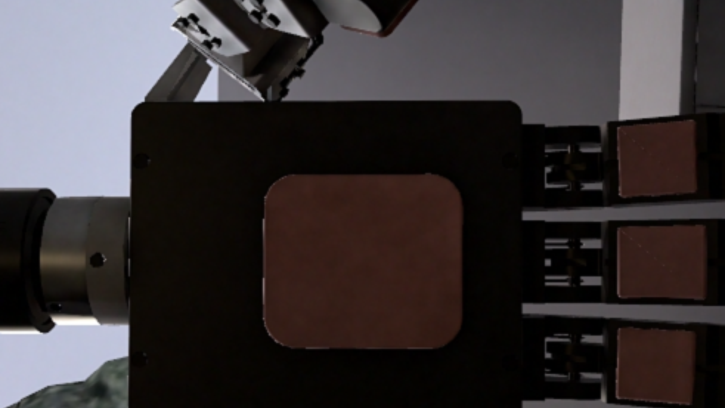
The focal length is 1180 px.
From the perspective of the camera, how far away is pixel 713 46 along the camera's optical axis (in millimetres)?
1435

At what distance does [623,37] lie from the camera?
1666 mm

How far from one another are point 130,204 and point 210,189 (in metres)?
0.027

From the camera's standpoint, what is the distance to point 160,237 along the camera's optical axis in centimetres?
39.6

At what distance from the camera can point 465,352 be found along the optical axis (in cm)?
38.7

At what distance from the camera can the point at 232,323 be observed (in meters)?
0.393

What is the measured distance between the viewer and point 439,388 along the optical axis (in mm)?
387

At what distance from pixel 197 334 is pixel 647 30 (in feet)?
4.187

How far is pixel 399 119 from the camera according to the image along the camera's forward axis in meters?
0.393

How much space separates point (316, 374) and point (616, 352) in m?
0.100

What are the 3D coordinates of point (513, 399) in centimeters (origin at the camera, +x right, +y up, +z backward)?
(4.9, -6.4, -38.5)

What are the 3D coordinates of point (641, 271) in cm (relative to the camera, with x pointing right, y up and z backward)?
(9.2, -2.2, -38.7)

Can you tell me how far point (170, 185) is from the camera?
39.7 cm

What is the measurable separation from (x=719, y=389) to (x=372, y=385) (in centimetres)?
11.3

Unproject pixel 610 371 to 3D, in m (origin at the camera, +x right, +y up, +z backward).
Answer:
(0.083, -0.056, -0.393)

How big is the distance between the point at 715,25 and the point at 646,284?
1126mm

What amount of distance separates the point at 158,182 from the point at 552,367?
14.8cm

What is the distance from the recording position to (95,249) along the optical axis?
394mm
